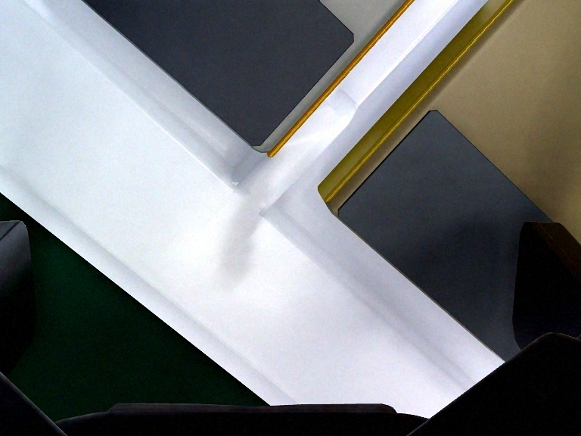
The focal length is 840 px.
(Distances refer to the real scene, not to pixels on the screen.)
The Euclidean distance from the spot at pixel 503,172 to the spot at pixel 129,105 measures 0.07 m.
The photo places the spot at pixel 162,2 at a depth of 0.14 m.
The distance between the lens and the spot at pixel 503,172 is 0.15 m.
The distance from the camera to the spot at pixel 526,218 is 0.16 m.
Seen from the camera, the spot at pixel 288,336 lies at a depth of 0.16 m.
